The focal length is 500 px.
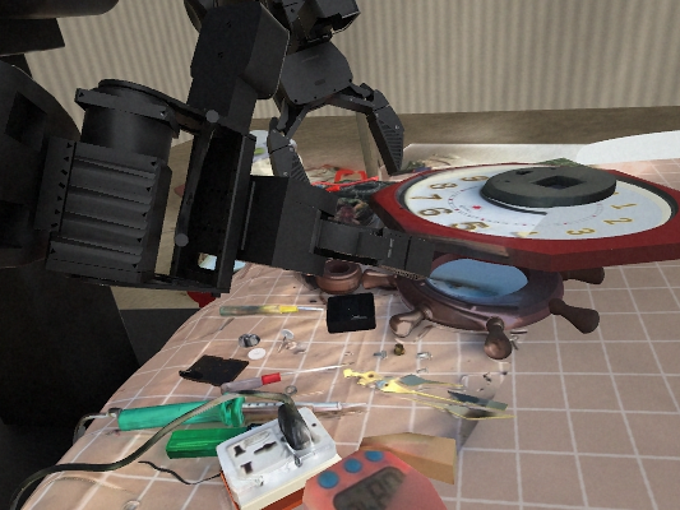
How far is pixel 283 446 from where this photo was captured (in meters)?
0.379

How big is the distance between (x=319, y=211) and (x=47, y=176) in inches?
5.96

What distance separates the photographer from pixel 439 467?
36.3 cm

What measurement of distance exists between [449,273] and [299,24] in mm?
336

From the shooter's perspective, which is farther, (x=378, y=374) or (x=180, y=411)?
(x=378, y=374)

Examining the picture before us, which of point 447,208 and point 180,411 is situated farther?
point 447,208

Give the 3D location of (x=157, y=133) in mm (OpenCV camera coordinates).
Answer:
(-88, -58, 240)

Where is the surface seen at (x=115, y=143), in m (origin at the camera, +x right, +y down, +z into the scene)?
(-0.103, -0.051, 0.229)

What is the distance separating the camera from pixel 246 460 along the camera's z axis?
0.369m

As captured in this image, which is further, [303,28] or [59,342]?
[59,342]

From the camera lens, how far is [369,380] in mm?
484

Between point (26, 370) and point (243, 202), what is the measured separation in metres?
0.640

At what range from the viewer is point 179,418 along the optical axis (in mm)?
382

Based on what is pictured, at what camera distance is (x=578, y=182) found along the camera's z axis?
742 millimetres

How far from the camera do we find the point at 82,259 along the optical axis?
0.227m

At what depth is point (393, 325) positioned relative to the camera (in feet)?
1.748

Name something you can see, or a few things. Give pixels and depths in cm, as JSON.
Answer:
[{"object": "dark round clock cover", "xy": [536, 189], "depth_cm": 71.5}, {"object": "black case", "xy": [338, 327], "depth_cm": 56.8}, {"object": "dark rectangular plate", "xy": [216, 372], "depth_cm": 52.5}, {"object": "red collared screwdriver", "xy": [264, 379], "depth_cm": 49.4}]

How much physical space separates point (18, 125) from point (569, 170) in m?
0.768
